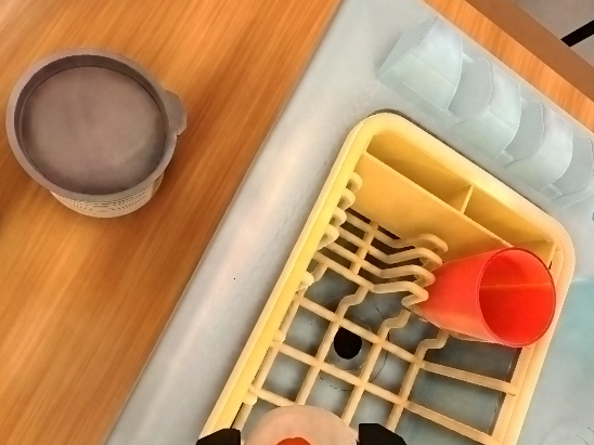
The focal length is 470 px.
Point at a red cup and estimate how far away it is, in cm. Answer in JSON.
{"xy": [476, 284], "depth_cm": 19.3}
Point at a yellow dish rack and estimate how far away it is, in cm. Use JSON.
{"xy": [396, 164], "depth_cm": 22.3}
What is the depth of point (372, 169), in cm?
20.1
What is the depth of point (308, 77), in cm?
19.7
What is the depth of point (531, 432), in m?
0.286
